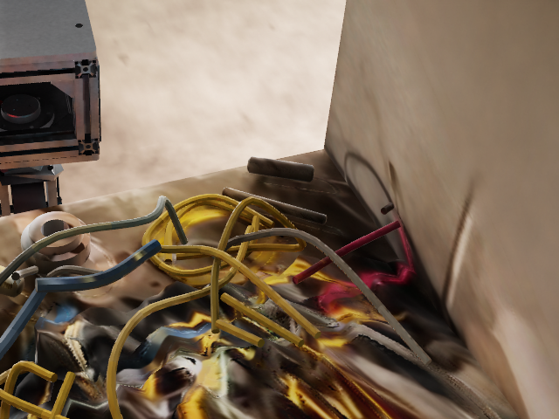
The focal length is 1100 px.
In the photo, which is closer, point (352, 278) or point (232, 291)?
point (352, 278)

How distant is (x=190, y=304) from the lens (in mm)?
546

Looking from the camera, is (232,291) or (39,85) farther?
(39,85)

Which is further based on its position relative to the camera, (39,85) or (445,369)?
(39,85)

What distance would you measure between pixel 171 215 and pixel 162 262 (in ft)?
0.101

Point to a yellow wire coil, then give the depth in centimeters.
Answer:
[186, 206], 60.6 centimeters

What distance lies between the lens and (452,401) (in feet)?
1.680

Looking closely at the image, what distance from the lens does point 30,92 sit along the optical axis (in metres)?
1.547

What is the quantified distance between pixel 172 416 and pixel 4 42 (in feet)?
3.194

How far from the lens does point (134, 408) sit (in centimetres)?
47.2

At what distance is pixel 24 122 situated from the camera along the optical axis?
1.480 m

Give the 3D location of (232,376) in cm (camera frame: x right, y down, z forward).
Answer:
(-2.1, 7.5, 49.5)

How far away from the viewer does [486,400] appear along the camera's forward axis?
20.41 inches

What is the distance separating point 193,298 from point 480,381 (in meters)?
0.143

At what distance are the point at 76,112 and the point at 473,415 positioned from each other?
98.6 centimetres

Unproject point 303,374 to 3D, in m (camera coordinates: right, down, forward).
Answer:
(0.011, 0.075, 0.500)

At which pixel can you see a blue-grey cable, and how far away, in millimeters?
(8, 343), 511 millimeters

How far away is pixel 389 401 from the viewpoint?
49.9 cm

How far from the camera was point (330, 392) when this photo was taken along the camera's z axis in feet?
1.622
